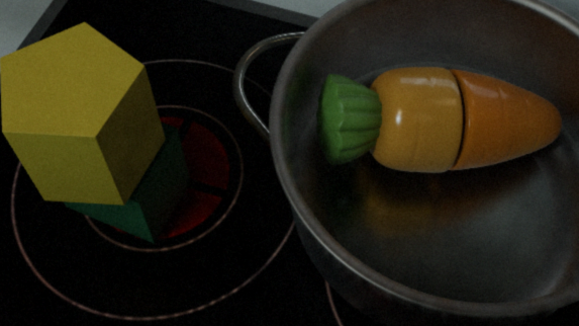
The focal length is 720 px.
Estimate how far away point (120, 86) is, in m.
0.20
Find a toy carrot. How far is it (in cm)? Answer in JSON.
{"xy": [486, 101], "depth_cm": 25.0}
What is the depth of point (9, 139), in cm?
19.2
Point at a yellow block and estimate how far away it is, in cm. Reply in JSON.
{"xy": [70, 108], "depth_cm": 19.4}
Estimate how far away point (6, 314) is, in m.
0.24
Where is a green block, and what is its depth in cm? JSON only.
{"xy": [137, 211], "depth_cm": 23.5}
